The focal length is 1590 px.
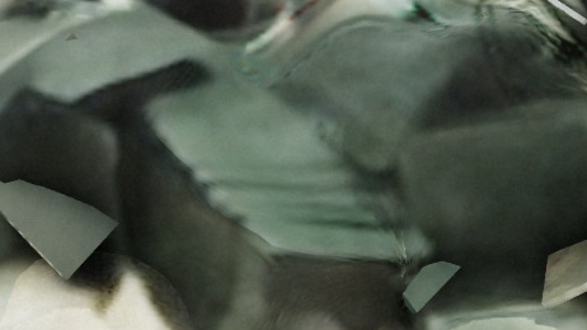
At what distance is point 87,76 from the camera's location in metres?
0.375

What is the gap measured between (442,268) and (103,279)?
85mm

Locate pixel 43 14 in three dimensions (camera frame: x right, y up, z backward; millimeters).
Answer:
(-65, 39, -413)

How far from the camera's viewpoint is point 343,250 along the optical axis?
0.365 m

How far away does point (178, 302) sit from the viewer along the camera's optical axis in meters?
0.402

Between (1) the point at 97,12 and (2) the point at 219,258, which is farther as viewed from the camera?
(1) the point at 97,12

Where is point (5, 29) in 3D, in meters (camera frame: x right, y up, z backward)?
(-0.074, 0.035, -0.406)

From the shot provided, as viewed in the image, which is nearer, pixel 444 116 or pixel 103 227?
pixel 444 116

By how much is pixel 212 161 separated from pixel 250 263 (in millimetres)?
26

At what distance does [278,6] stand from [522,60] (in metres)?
0.072

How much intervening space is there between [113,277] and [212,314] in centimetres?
2.8

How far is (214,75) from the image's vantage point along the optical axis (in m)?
0.403

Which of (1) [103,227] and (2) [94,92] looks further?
(1) [103,227]

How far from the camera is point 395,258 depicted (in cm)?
37.4

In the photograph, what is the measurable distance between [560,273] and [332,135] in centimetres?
6.5

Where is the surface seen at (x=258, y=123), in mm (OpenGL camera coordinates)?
(-9, 10, -391)

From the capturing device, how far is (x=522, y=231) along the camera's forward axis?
39.8cm

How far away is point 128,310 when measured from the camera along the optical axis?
1.293ft

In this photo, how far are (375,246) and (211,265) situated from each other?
4.4 centimetres

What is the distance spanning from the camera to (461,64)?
375 millimetres

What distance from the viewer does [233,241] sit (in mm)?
370
